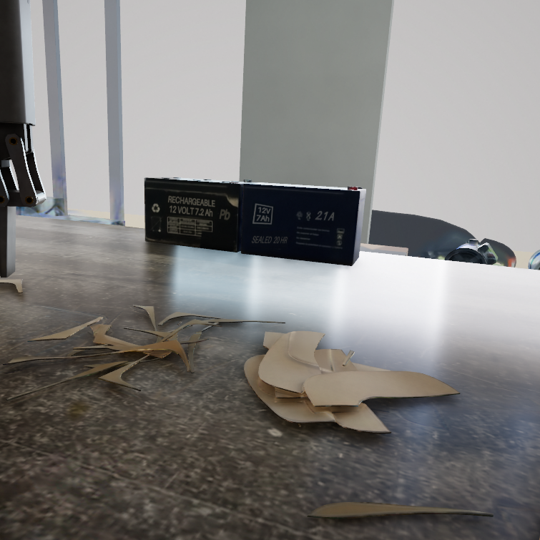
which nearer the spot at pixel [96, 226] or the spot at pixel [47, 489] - The spot at pixel [47, 489].
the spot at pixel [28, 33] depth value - 13.8 in.
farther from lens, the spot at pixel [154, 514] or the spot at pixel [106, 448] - The spot at pixel [106, 448].
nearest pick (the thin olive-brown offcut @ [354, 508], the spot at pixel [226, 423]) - The thin olive-brown offcut @ [354, 508].
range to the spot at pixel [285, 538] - 6.3 in.
